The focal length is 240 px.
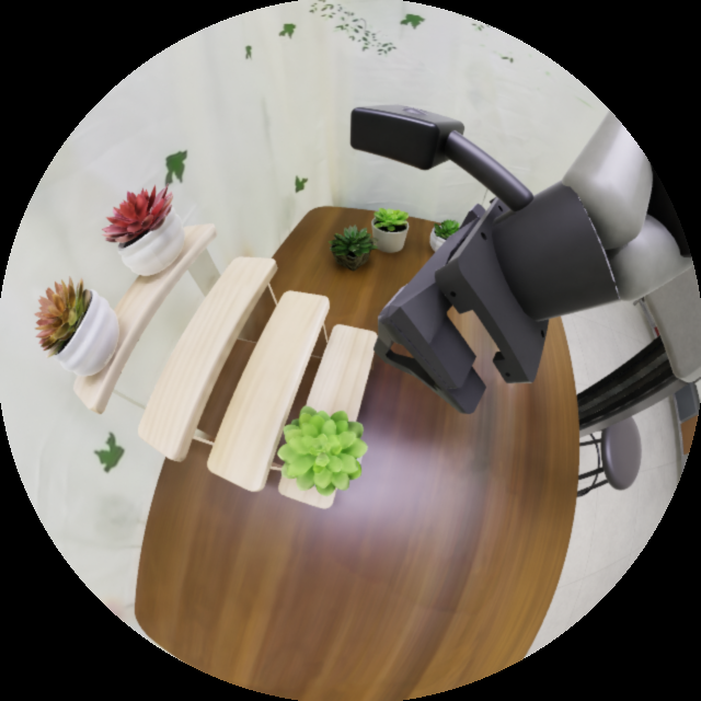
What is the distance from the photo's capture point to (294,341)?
22.4 cm

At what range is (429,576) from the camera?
0.599 ft

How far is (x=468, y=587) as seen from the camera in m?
0.167

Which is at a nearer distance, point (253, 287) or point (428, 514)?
point (253, 287)

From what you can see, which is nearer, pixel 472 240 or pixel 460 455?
pixel 472 240

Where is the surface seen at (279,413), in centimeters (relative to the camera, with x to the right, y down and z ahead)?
(-5.8, 5.2, 19.0)

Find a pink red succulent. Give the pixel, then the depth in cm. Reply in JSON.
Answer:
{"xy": [130, 227], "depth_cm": 10.9}

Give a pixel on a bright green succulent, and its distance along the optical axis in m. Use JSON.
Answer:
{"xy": [383, 223], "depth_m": 0.388}

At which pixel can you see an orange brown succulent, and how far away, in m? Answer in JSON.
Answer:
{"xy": [87, 340], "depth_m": 0.088}

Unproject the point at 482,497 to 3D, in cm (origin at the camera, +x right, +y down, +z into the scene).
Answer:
(15.9, 17.8, 22.7)

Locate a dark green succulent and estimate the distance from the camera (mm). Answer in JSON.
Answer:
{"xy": [341, 248], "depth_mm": 376}

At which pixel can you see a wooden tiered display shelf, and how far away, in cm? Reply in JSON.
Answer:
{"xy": [296, 325], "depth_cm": 23.3}

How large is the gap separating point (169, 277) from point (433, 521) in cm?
35.8

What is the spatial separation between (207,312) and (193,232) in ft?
0.287

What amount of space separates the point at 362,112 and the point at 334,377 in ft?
0.751

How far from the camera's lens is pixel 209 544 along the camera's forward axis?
7.87 inches

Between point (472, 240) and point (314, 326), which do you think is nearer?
point (472, 240)

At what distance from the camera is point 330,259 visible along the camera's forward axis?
0.433 metres

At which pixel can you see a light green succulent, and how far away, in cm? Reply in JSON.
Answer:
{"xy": [319, 438], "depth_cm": 16.5}

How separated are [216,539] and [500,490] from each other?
1.173 ft

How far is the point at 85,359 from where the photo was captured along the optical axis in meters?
0.090

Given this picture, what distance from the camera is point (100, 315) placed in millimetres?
98

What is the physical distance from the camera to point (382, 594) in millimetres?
175
